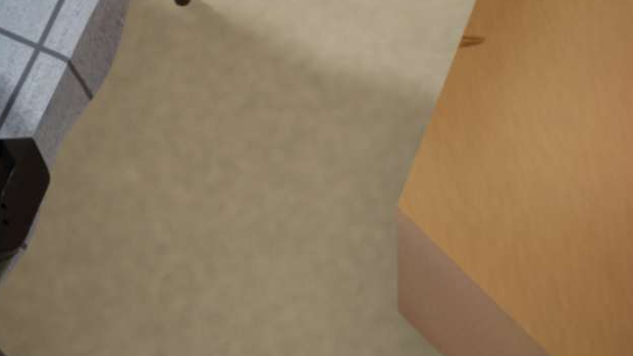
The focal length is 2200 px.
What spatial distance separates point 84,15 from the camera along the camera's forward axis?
2.151 metres

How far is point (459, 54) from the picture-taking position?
2.163m

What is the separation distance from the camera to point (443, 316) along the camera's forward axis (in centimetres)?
237.5

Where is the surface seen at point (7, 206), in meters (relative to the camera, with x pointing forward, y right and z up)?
(1.593, -0.223, -0.021)

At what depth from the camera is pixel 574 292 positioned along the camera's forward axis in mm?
2093

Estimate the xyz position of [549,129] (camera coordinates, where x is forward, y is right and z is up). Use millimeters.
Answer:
(2138, 227, 48)

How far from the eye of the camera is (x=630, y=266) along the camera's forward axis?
209.8 centimetres

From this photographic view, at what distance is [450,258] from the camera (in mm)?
2111

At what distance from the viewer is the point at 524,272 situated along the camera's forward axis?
6.892ft

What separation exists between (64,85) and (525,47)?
45.3cm

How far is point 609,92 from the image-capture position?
214.6 cm

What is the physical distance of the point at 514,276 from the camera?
82.68 inches

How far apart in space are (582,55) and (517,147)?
4.49 inches

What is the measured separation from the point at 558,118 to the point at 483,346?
0.986 ft

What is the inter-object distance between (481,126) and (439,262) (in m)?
0.141

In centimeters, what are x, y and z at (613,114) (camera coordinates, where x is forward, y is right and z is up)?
(213.9, 28.8, 6.1)

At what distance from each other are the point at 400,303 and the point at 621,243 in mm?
481

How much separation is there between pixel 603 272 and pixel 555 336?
7.8 cm
